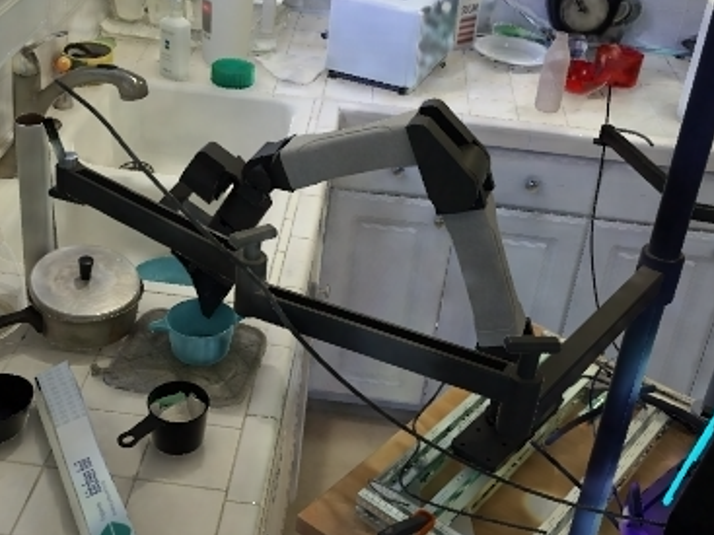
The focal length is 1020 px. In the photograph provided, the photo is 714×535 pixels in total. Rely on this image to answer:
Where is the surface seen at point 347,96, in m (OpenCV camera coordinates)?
(-0.022, -0.392, 2.304)

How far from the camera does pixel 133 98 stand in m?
1.775

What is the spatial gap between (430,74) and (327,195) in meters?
0.400

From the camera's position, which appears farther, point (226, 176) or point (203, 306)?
point (203, 306)

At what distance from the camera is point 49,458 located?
1248 millimetres

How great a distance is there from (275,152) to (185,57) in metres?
1.052

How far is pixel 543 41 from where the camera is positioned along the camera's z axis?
2.770 meters

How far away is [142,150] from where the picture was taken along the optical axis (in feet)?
7.629

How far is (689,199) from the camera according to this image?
879mm

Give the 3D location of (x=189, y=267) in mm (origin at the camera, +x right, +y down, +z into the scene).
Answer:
(-233, 0, 1408)

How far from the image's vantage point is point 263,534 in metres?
1.338

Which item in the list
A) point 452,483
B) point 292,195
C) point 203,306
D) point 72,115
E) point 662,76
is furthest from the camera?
point 662,76

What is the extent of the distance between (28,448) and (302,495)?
4.345 feet

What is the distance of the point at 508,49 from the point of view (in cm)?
267.2

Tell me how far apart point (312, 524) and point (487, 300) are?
357mm

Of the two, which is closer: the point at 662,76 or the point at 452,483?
the point at 452,483

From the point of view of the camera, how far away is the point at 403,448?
142.8cm
